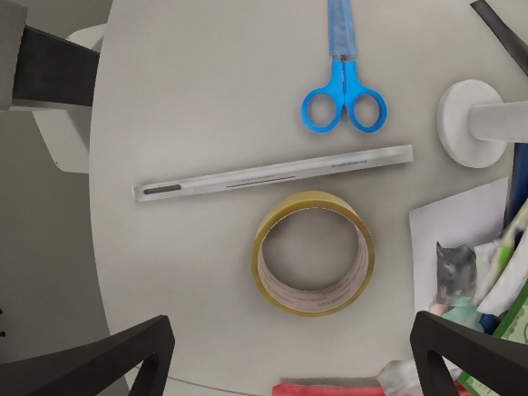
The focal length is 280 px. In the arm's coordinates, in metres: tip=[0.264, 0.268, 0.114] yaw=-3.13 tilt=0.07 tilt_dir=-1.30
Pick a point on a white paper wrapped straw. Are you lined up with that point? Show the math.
White paper wrapped straw: at (159, 189)
Going straight down, the gripper lands at: (293, 229)
Error right in the picture ≈ -0.102 m
Error up in the picture ≈ 0.032 m
Picture right, in the arm's axes = (cos(yaw), sin(yaw)) = (cos(-3.13), sin(-3.13)) = (-1.000, -0.012)
Picture up, in the arm's axes = (-sin(yaw), cos(yaw)) = (0.012, -1.000)
Move = error right · picture right + error up · picture up = -0.102 · (-1.000, -0.012) + 0.032 · (0.012, -1.000) = (0.102, -0.031) m
Target = tip + move = (0.264, 0.268) + (0.102, -0.031) = (0.366, 0.237) m
Length of the move = √(0.102² + (-0.031)²) = 0.107 m
Lined up (within 0.02 m)? 0.107 ≥ 0.02, so no
